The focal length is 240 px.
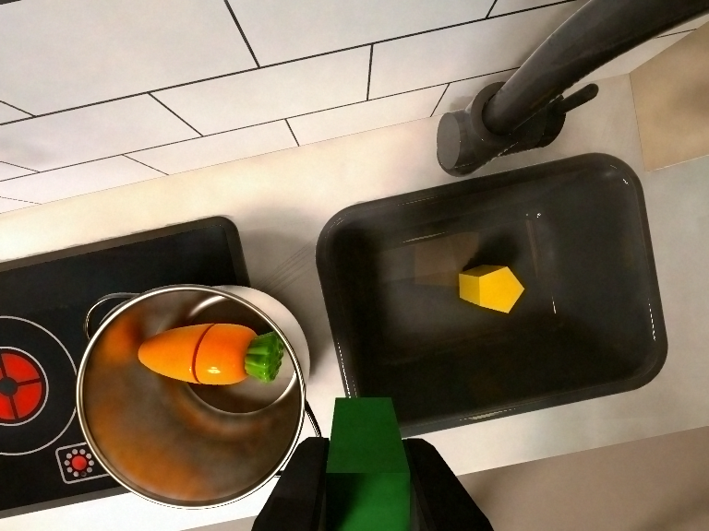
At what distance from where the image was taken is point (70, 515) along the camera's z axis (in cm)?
18.5

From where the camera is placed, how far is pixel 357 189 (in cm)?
17.4

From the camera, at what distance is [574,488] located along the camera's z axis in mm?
304

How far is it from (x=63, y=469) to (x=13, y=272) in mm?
154

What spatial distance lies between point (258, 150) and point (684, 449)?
60.1cm

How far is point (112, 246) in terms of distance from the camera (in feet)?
0.563

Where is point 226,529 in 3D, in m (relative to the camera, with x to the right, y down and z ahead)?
(-0.168, 0.347, 0.308)

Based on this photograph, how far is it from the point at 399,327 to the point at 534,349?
125 millimetres

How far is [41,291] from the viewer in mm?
174

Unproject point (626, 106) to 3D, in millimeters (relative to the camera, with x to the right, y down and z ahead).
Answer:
(197, -115, 170)

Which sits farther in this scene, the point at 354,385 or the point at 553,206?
the point at 553,206

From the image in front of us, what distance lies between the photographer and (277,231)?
17.5 cm

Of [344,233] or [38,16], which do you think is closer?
[38,16]

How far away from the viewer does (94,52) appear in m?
0.080

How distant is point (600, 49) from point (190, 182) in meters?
0.222

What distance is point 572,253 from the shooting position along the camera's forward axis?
0.699 feet

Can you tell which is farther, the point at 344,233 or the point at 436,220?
the point at 436,220

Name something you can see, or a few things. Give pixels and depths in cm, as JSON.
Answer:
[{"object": "green block", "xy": [368, 479], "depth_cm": 7.2}, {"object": "carrot", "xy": [231, 346], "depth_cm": 14.0}, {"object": "tap spout", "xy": [506, 112], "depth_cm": 11.0}, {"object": "yellow block", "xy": [498, 293], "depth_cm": 19.9}, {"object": "tap lever", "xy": [589, 93], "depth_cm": 11.2}]
